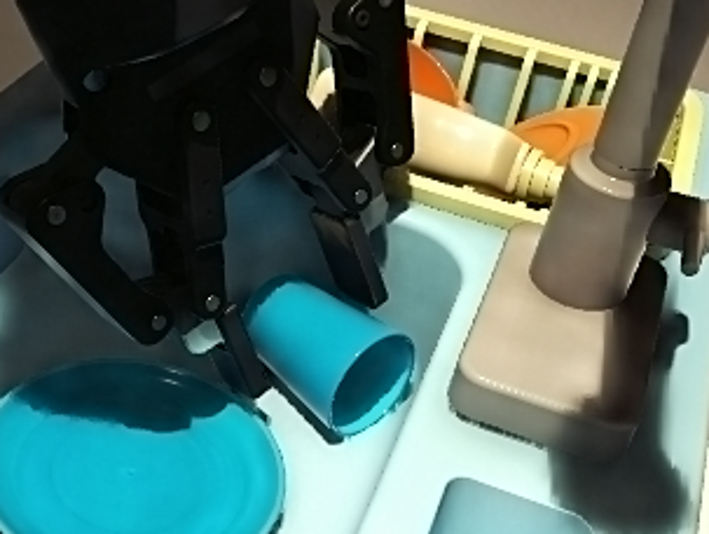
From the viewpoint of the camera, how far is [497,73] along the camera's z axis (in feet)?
1.639

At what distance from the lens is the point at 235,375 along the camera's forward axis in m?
0.356

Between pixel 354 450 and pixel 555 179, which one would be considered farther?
pixel 555 179

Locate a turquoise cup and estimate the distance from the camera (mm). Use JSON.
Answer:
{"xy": [328, 347], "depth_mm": 357}

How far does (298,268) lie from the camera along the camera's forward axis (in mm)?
403

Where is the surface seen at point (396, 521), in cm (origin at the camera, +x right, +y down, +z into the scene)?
(1.1, 6.4, 27.2)

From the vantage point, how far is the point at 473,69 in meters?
0.502

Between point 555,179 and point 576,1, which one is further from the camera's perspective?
point 576,1

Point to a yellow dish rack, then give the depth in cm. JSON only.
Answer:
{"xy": [595, 66], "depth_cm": 48.0}

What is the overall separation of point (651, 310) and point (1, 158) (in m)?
0.227

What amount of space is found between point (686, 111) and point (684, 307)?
12.3cm

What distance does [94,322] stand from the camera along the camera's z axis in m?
0.398

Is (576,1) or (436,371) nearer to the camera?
(436,371)

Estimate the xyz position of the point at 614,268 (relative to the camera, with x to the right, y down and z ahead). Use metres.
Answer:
(0.073, 0.001, 0.317)

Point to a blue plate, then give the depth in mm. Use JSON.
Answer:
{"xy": [209, 471], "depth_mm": 348}

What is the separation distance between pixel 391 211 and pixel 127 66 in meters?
0.121

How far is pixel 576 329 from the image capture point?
0.318 m

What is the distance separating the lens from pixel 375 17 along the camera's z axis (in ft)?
1.109

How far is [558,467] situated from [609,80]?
0.751 feet

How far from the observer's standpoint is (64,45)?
11.12 inches

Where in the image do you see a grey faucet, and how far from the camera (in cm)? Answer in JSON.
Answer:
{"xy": [553, 298], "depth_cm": 32.7}
